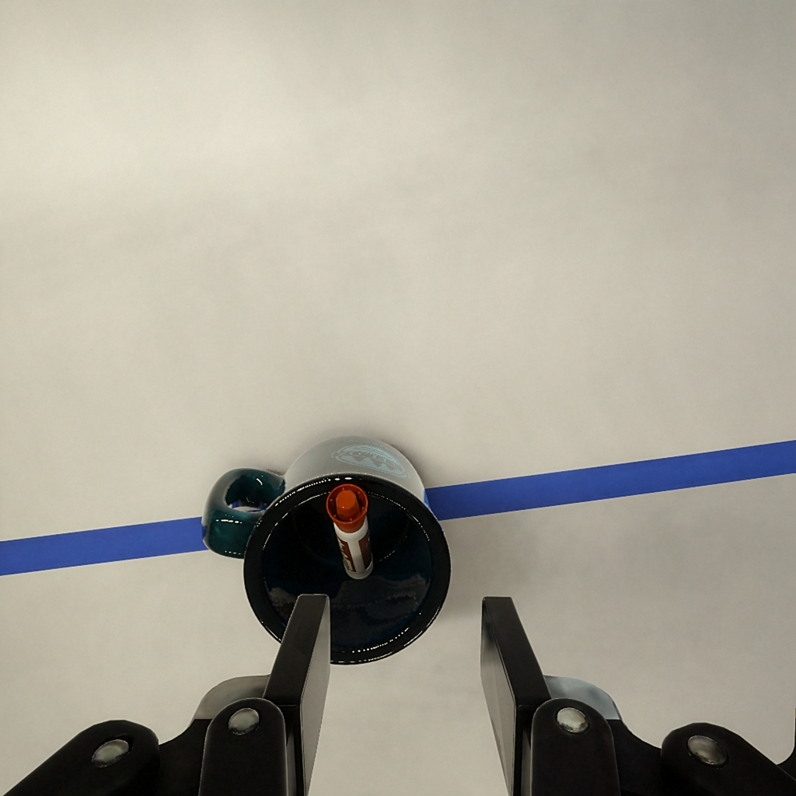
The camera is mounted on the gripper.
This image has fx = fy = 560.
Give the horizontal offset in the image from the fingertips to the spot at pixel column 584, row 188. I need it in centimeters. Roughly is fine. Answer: 11 cm to the right.
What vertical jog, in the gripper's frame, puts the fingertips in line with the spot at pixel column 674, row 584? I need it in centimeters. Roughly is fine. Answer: 12 cm down.
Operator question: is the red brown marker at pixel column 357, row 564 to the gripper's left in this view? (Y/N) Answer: Y.
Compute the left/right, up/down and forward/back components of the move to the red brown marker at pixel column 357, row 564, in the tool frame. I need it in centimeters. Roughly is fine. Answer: 2 cm to the left, 7 cm down and 18 cm forward.
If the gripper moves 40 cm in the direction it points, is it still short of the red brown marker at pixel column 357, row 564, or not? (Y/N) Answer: N.
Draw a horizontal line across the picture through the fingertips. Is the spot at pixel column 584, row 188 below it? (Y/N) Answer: N.
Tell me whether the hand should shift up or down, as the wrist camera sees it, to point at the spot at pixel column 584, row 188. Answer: Up.
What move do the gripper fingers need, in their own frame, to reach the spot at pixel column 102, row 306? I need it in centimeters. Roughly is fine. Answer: 18 cm to the left, 7 cm up and 22 cm forward.
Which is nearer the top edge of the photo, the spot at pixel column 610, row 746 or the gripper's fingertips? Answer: The gripper's fingertips.
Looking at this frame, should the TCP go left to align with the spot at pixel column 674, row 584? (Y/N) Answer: N.
